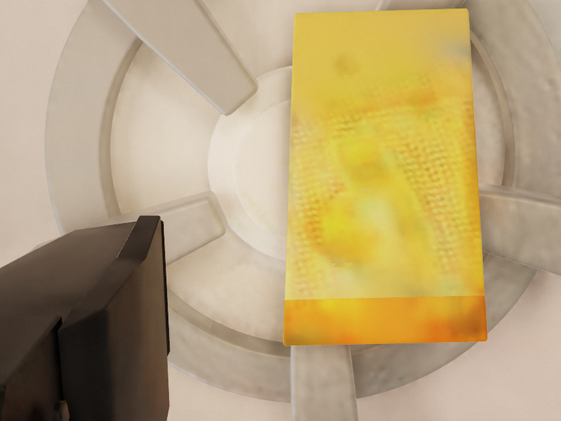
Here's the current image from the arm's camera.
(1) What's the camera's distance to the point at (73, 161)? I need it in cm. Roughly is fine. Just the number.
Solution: 19
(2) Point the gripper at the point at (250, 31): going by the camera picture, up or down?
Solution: up
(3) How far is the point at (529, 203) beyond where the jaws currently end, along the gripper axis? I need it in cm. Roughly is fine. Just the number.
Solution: 8
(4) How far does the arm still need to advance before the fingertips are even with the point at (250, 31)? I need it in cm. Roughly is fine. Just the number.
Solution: 10
